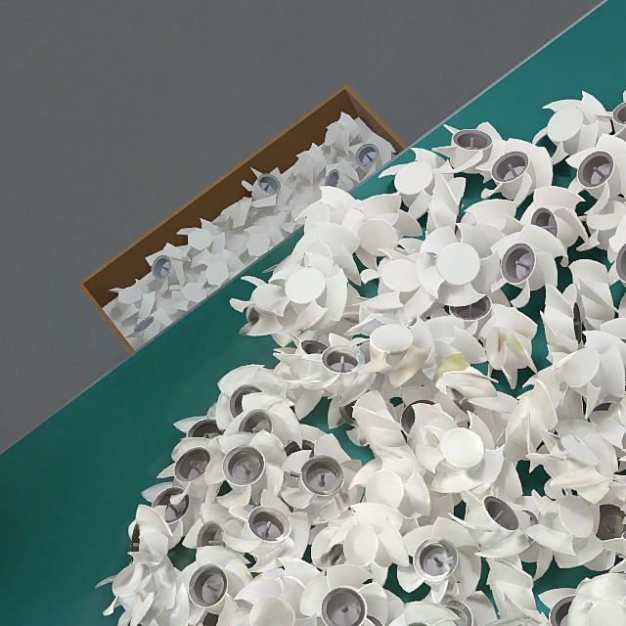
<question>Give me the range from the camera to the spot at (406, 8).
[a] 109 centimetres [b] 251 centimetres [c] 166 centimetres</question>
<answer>b</answer>
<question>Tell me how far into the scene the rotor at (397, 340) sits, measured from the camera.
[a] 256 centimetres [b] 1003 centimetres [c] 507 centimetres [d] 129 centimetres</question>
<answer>d</answer>
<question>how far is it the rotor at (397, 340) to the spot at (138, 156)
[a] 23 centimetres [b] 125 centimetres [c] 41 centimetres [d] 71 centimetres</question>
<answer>b</answer>
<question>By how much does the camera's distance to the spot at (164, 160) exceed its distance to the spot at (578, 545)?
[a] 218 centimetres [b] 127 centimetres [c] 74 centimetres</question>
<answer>b</answer>
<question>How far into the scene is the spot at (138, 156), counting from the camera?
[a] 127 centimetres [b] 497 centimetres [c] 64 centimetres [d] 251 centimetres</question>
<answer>d</answer>
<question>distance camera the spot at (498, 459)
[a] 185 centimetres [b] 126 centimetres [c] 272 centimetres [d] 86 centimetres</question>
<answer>b</answer>
